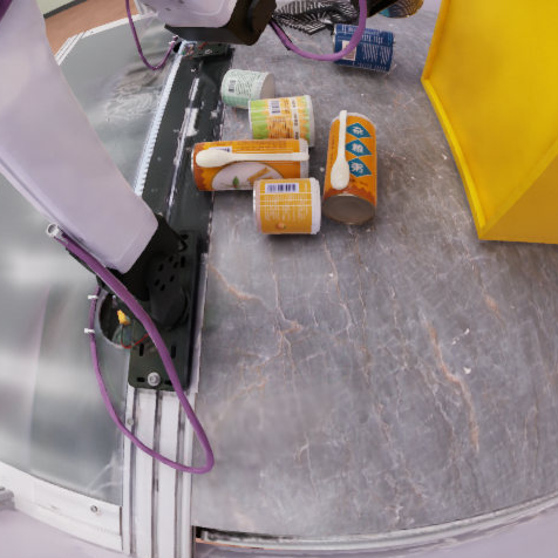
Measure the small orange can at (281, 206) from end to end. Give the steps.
True size ≈ 6.5 cm
Opposite edges: (253, 207), (311, 205)
Size in pixels = √((311 - 253)² + (207 - 205)²) = 58 px
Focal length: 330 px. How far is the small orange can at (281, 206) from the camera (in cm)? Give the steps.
Distance = focal length × true size / size in pixels = 330 × 6.5 / 58 = 37.0 cm
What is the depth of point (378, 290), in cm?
36.9
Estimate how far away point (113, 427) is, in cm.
35.0
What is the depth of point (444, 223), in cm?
38.4
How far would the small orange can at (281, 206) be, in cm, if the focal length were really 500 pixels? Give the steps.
Distance = focal length × true size / size in pixels = 500 × 6.5 / 58 = 56.0 cm
